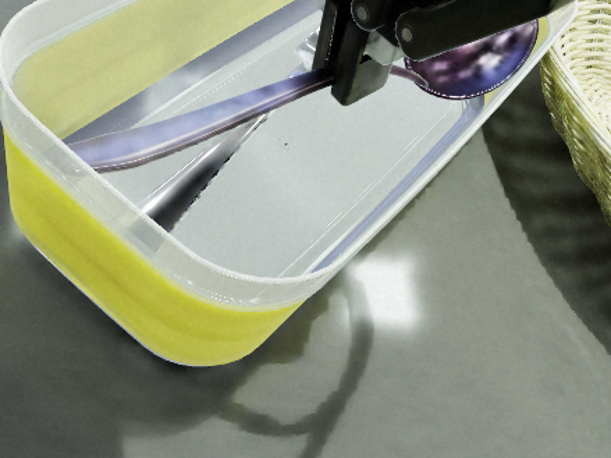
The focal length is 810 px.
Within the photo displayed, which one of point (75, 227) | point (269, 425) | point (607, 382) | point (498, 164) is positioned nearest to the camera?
point (75, 227)

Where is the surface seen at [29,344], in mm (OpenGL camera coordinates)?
(-81, -34, -240)

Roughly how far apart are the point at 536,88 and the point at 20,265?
271 mm

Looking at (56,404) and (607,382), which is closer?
(56,404)

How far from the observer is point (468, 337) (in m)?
0.299

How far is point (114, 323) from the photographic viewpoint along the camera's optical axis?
9.99 inches

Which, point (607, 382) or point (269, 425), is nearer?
point (269, 425)

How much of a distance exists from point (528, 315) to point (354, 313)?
7.5 cm

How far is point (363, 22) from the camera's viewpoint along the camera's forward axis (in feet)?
0.797

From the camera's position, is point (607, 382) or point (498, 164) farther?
point (498, 164)

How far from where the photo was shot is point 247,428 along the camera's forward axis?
9.78 inches

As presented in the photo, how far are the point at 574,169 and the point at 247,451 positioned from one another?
0.720ft

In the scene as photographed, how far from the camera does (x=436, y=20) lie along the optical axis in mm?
218

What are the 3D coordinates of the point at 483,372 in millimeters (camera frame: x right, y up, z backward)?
(64, -51, -292)

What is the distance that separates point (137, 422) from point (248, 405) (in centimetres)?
3.5

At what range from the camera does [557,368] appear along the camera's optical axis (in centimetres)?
30.5

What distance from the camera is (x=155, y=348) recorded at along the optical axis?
0.240 meters

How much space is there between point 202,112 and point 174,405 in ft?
0.292

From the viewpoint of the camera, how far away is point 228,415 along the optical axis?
0.249 meters

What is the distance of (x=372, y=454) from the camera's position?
10.14 inches

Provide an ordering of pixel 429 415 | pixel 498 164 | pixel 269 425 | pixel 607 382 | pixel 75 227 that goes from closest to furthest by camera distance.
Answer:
pixel 75 227
pixel 269 425
pixel 429 415
pixel 607 382
pixel 498 164

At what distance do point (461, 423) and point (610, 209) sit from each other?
4.91 inches

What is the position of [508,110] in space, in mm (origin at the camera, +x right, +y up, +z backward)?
(98, 57, -391)
